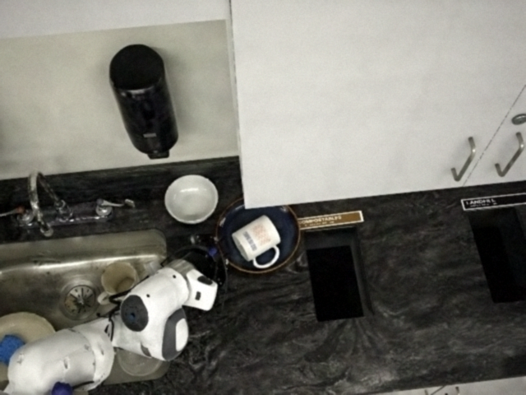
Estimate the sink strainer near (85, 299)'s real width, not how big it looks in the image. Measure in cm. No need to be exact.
8
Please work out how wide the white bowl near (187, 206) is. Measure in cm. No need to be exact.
14
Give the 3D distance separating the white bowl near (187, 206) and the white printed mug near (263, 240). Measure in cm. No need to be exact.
26
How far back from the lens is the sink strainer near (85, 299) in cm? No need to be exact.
170
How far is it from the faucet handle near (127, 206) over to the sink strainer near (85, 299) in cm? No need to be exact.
34
